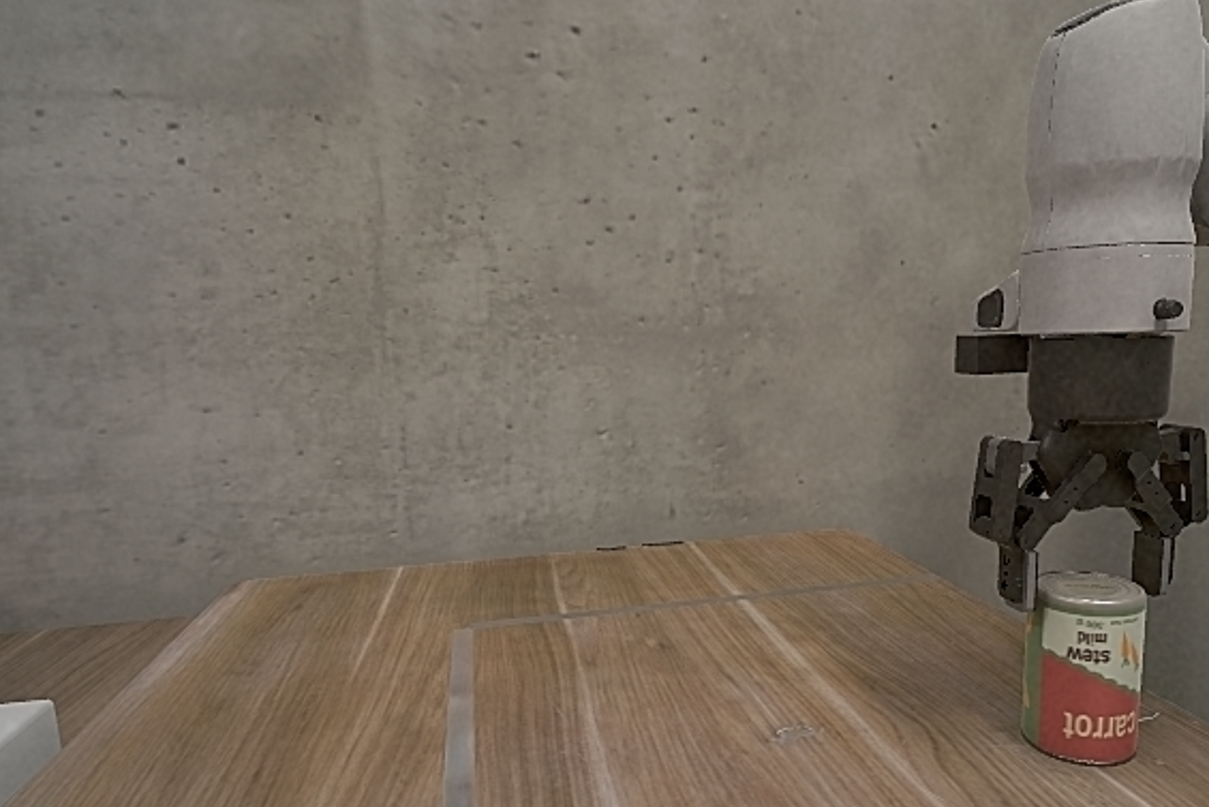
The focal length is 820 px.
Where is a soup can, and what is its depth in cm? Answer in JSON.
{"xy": [1075, 615], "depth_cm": 47.7}
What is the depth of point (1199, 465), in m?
0.493
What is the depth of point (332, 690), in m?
0.623
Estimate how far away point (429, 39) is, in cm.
88.5
